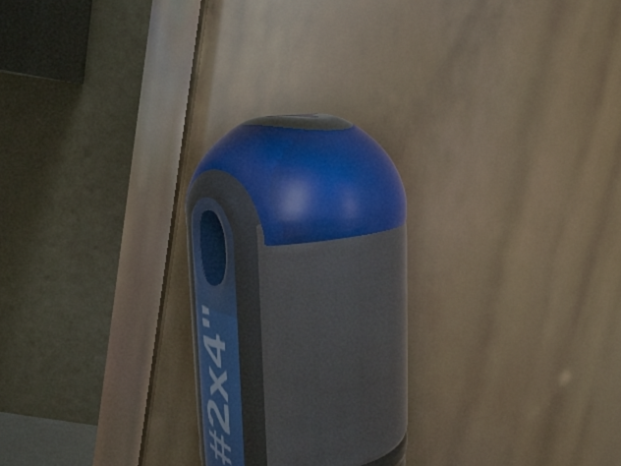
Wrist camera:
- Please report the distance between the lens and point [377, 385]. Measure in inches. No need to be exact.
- 5 inches
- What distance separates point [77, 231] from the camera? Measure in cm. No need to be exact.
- 102 centimeters
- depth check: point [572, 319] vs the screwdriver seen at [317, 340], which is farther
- point [572, 319]
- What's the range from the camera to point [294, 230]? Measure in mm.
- 110 millimeters
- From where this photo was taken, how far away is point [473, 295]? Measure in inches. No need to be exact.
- 6 inches
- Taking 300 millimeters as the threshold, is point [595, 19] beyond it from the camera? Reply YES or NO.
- NO
